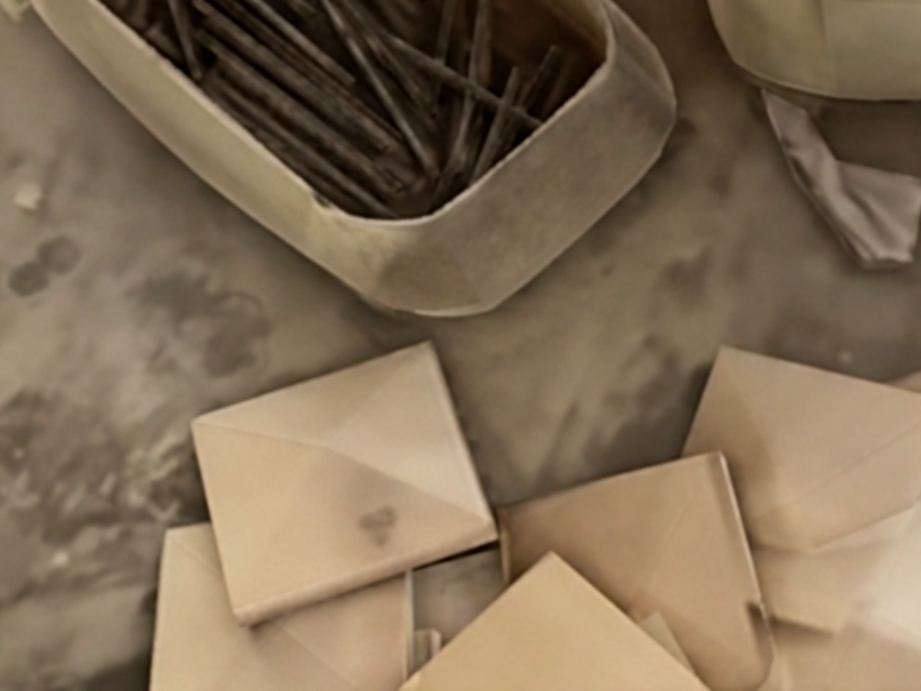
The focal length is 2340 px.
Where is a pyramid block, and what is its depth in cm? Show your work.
Location: (343, 438)
Opposite edges: (213, 524), (465, 438)
Apparent span = sqrt((465 - 213)^2 + (524 - 438)^2) = 266 px
Physical span ≈ 6.9 cm
Depth = focal length * physical span / apparent span = 2340 * 6.9 / 266 = 60.7 cm
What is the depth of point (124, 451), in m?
0.645
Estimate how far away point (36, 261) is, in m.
0.669
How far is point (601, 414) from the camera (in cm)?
65.5
